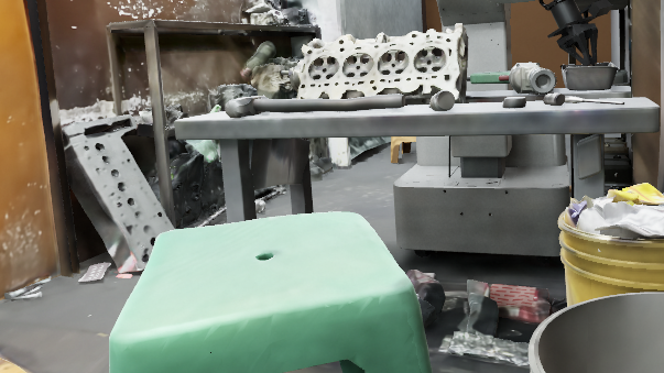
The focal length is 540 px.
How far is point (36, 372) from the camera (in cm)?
118.9
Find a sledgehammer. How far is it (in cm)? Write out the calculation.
Location: (253, 103)
Endpoints: (225, 107), (405, 98)
Size in pixels = √((405 - 225)² + (107 - 98)²) = 180 px
Actual size ≈ 35.4 cm
Distance = focal length · actual size / size in pixels = 540 · 35.4 / 180 = 106.2 cm
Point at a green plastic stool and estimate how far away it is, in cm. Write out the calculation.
Location: (355, 297)
Endpoints: (109, 339), (426, 339)
Size in pixels = 426 - 109 = 317 px
Actual size ≈ 28.4 cm
Distance = focal length · actual size / size in pixels = 540 · 28.4 / 317 = 48.4 cm
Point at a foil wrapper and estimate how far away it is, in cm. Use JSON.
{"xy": [485, 347], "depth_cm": 109.5}
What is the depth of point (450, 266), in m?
1.569
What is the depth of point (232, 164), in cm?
112.2
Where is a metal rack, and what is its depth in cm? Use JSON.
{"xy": [143, 130], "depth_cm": 189.1}
